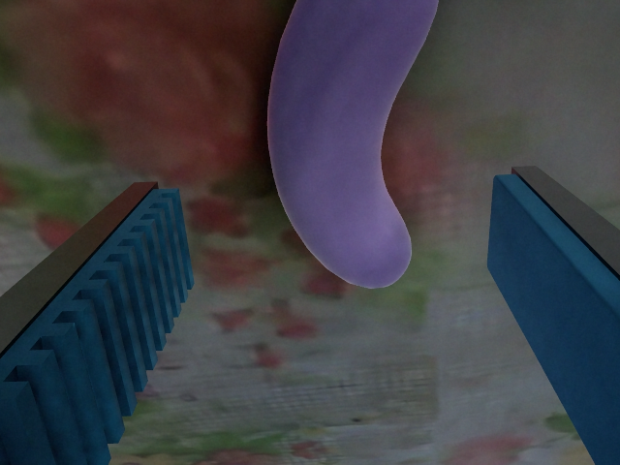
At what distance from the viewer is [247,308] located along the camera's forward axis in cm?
15.1

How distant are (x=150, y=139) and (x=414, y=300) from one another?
0.260ft

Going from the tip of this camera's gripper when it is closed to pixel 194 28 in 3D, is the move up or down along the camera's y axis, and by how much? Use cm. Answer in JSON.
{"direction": "up", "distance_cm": 3.2}

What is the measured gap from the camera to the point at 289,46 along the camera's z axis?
0.251 feet

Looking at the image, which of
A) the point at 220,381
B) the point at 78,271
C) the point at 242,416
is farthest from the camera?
the point at 242,416

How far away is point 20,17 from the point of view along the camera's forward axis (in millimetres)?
90

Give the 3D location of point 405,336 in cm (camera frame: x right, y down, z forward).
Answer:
(2.8, 3.0, 16.1)

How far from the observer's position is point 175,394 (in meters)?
0.188

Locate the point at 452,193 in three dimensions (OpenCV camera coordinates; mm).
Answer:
(31, -8, 117)

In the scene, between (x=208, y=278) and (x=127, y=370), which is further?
(x=208, y=278)

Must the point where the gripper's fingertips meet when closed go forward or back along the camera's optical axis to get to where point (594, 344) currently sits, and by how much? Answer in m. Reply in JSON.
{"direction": "back", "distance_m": 0.036}

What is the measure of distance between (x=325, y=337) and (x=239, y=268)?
39mm

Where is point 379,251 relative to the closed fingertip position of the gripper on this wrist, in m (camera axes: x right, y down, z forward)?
(0.009, 0.004, 0.017)

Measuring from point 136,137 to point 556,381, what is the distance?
3.28 inches

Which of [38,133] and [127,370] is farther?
[38,133]

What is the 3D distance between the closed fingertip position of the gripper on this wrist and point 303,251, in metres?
0.047

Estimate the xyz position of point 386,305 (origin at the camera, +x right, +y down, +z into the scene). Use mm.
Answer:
(21, 20, 149)

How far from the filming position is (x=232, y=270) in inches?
5.45

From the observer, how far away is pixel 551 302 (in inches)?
2.36

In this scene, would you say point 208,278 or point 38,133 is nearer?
point 38,133

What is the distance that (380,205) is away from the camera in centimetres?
9.8

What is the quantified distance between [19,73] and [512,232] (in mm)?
85

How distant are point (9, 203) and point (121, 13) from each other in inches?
2.16

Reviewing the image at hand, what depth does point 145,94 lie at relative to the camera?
9.9 centimetres

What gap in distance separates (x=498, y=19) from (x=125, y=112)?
0.219 ft

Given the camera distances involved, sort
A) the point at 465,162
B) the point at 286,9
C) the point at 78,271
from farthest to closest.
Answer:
the point at 465,162
the point at 286,9
the point at 78,271

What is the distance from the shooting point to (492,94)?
9.9 centimetres
